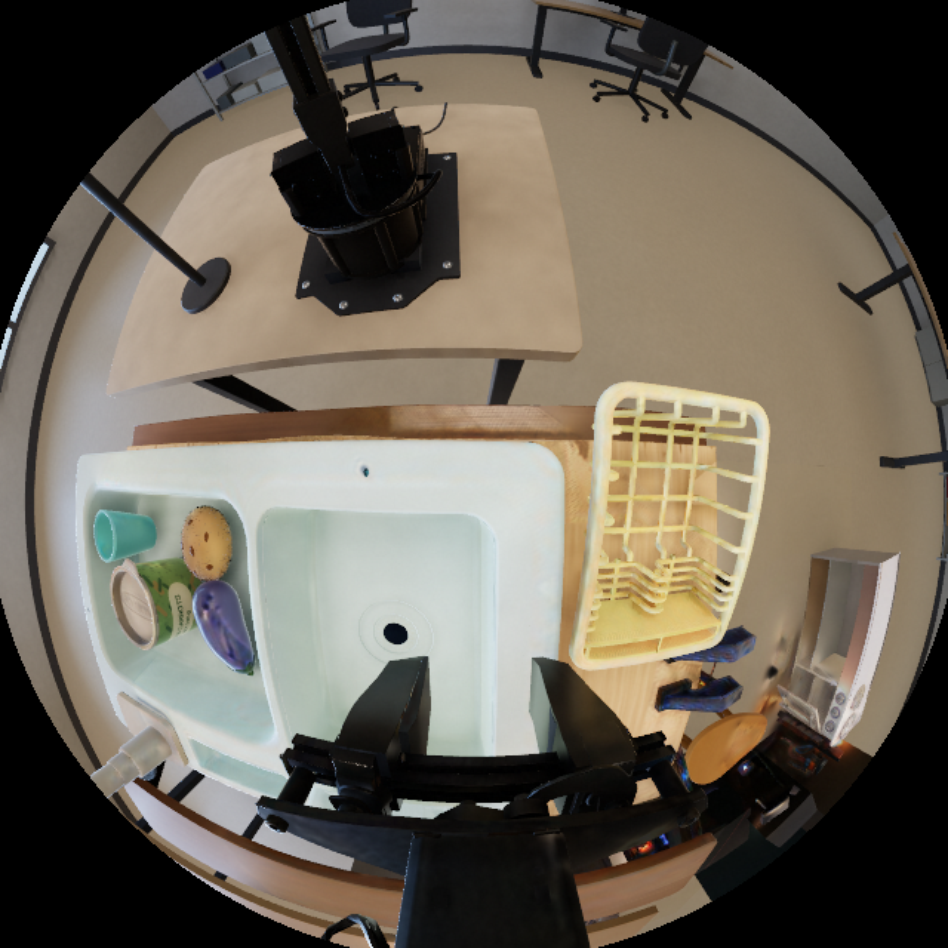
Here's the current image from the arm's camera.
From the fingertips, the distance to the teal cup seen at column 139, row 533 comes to 28.7 cm.
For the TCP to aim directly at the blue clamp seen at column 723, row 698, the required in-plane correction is 20.3 cm to the right and 11.5 cm down.
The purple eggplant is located 18.2 cm from the end effector's fingertips.
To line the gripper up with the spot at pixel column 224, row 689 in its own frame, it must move 10.3 cm down.
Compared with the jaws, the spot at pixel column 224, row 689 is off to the left.
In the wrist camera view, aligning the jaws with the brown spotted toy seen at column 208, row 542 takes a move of 18.1 cm to the left and 2.4 cm up.
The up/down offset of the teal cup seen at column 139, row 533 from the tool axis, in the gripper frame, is 2.1 cm up.
